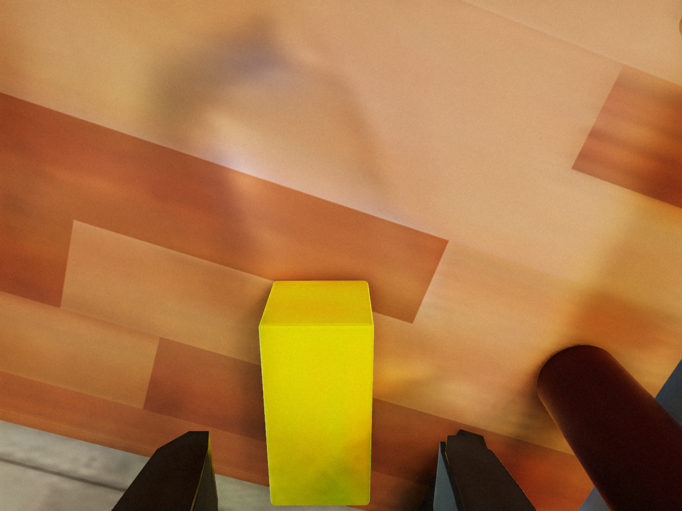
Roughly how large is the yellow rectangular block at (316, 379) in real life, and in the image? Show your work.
Real size ≈ 6.5 cm
Opposite edges: (316, 280), (316, 505)
Apparent size = 505 − 280 = 225 px
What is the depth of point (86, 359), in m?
0.15
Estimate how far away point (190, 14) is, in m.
0.12
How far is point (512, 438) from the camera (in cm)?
16.6
